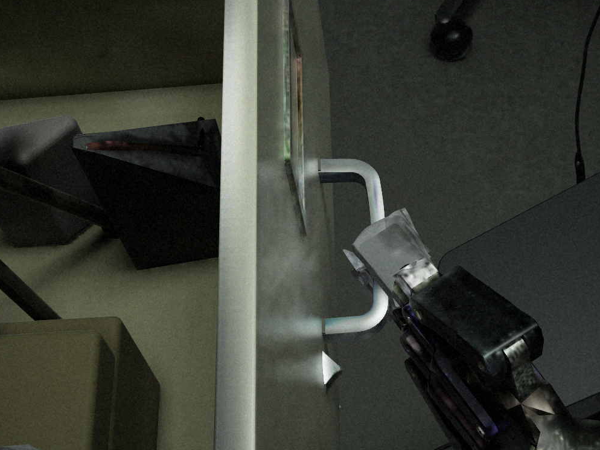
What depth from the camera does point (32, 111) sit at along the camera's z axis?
680 millimetres

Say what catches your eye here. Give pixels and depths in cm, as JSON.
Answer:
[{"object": "black container", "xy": [138, 199], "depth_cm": 55.4}]

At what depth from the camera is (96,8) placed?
614 millimetres

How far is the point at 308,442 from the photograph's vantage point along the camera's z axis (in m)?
0.401

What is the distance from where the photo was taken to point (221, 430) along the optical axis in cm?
26.8

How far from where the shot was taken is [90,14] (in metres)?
0.619

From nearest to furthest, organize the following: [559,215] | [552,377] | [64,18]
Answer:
[64,18]
[552,377]
[559,215]

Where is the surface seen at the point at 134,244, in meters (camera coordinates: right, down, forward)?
(-0.088, 0.010, 0.591)

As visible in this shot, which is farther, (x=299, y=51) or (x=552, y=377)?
(x=552, y=377)

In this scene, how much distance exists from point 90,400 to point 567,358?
483mm

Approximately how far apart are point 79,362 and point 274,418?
7.15 inches

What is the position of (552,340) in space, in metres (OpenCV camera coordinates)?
(0.193, 0.088, 0.854)

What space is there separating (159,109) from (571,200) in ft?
1.290

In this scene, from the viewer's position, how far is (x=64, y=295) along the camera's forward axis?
0.614 metres

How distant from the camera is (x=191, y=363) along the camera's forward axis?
585 mm

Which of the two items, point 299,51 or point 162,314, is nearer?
point 299,51

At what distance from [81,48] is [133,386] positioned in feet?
0.724

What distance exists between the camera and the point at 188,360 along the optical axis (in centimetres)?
58.6
